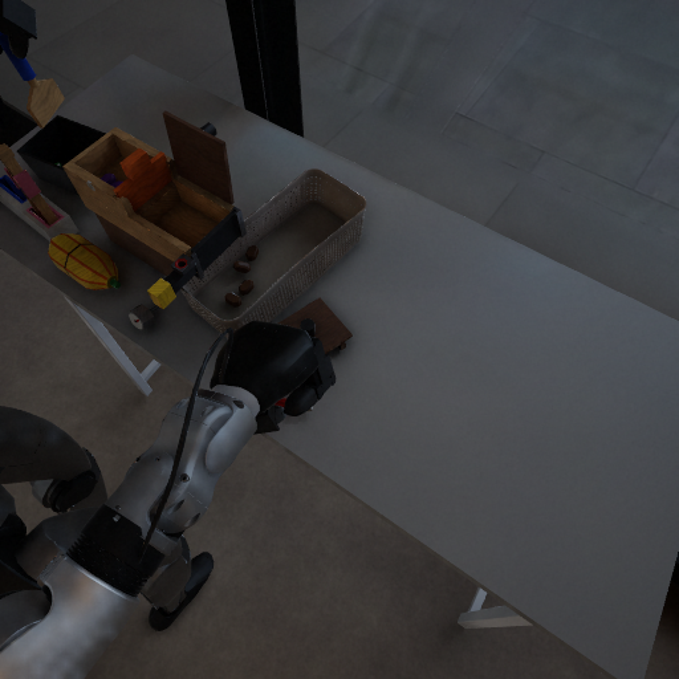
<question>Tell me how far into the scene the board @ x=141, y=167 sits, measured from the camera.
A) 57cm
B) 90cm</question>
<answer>A</answer>
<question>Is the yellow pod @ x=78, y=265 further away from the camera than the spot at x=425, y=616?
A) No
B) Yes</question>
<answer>A</answer>
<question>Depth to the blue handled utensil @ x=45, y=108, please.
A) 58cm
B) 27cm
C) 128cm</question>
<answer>A</answer>
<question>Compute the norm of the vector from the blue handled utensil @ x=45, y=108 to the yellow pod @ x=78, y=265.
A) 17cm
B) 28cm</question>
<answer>A</answer>
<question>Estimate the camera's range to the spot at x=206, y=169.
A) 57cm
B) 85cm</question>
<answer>A</answer>
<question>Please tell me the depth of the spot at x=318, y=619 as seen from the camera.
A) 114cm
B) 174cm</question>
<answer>A</answer>
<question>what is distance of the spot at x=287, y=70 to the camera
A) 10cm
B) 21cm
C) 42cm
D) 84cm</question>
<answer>D</answer>
